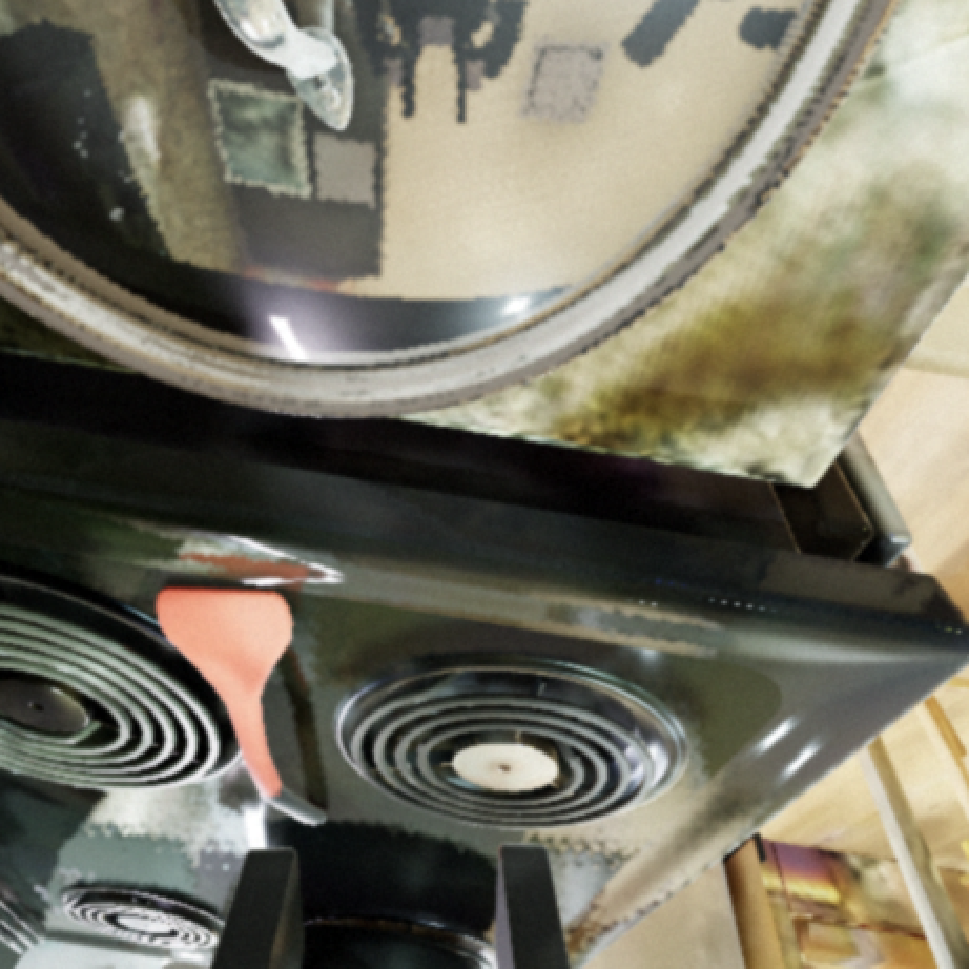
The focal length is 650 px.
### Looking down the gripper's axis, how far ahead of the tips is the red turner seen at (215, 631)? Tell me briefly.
15.2 centimeters ahead.

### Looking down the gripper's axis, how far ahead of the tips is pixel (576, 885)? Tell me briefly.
25.2 centimeters ahead.

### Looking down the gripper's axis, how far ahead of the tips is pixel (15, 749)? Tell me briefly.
22.4 centimeters ahead.

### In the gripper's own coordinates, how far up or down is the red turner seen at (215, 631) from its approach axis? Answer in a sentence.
It's 5.5 centimeters down.

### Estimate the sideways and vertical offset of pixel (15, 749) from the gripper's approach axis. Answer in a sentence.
Move 23.0 centimeters left and 18.1 centimeters down.

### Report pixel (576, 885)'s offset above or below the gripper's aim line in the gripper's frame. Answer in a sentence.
Move the gripper 32.3 centimeters down.

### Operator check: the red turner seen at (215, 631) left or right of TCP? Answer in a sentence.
I'm going with left.

